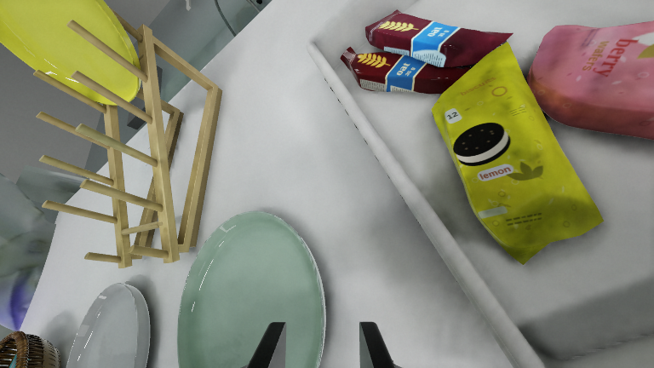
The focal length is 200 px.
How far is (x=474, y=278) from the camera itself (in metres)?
0.092

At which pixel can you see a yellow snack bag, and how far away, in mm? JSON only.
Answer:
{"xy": [478, 110], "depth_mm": 133}

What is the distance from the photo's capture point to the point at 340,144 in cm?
21.2

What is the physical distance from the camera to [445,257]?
10.0 centimetres

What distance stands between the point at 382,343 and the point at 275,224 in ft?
0.514

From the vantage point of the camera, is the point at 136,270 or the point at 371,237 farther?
the point at 136,270

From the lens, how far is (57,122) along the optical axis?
26.3 centimetres

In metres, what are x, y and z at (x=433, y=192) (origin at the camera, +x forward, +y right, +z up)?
(0.151, 0.080, -0.006)

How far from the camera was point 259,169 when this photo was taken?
25.9cm

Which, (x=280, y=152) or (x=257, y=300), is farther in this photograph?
(x=280, y=152)

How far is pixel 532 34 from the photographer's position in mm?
152

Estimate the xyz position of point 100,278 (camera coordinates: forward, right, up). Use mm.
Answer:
(370, -417, -174)

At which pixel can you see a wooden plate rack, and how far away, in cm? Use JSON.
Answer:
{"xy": [163, 159], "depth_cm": 25.3}

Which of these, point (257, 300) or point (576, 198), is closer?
point (576, 198)

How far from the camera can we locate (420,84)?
17.0 cm

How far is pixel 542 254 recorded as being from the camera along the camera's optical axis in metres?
0.115

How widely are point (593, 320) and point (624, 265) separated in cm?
3.2

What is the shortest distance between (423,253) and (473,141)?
0.084 metres

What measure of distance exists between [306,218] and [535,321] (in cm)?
17.0
